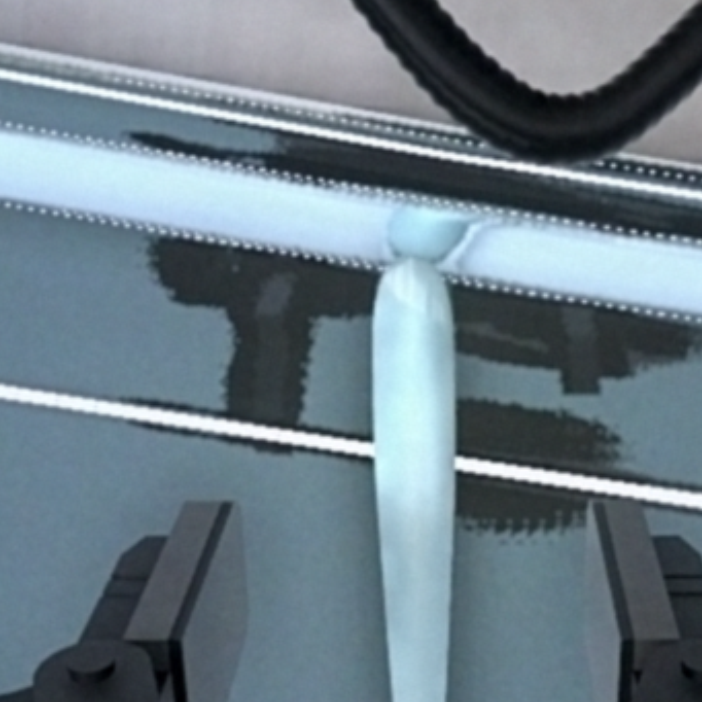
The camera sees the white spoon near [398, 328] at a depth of 19.9cm.
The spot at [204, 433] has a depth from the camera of 21.4cm.
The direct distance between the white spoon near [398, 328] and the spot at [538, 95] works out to 8.3cm.
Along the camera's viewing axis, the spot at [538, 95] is 11.9cm out.
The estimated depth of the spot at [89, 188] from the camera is 19.4cm.
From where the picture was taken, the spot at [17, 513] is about 22.1cm away.
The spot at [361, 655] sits 22.7cm from the camera.
